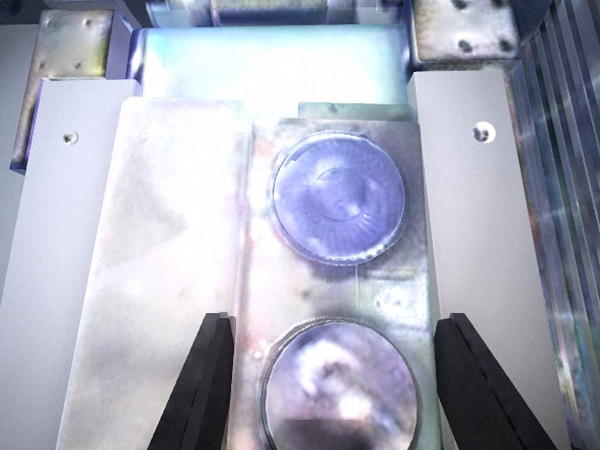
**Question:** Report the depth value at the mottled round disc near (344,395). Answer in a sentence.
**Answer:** The camera is 8.6 cm from the mottled round disc near (344,395).

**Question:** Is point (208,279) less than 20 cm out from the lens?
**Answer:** yes

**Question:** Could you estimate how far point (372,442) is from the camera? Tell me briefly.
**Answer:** Around 8.4 cm.

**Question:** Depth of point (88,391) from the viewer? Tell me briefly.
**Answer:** 9.9 cm, roughly.

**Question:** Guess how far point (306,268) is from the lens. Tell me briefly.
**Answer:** 9.8 cm or so.

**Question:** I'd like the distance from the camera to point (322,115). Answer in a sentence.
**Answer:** I'd say 12.2 cm.

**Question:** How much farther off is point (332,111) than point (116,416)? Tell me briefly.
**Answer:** About 2.5 cm.

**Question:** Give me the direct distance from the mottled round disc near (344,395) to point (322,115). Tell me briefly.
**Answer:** Around 10.2 cm.

